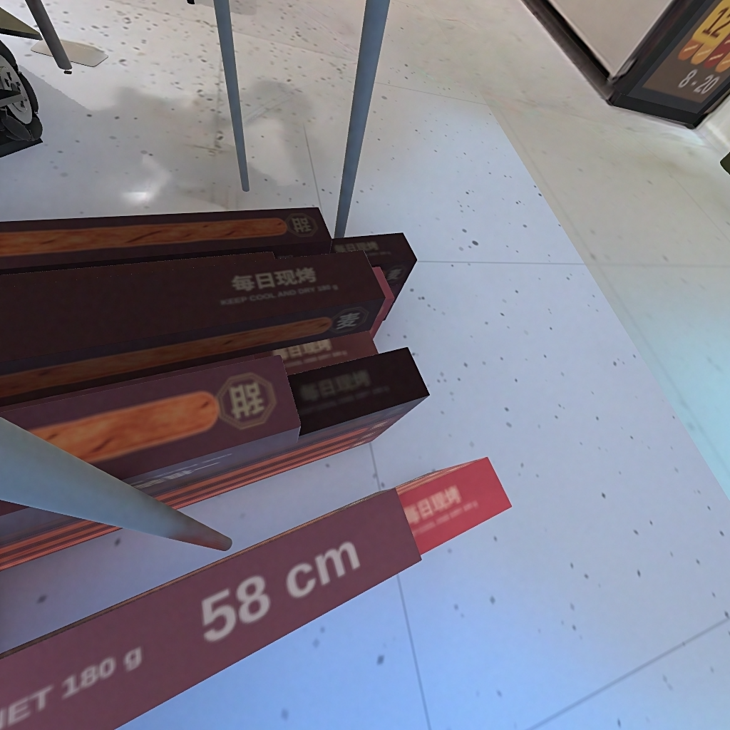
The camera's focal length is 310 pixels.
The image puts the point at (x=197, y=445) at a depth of 7.6 inches.
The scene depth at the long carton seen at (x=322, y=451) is 16.2 inches.
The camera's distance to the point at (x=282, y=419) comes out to 8.4 inches.
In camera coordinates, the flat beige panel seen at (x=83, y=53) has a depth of 29.9 inches.
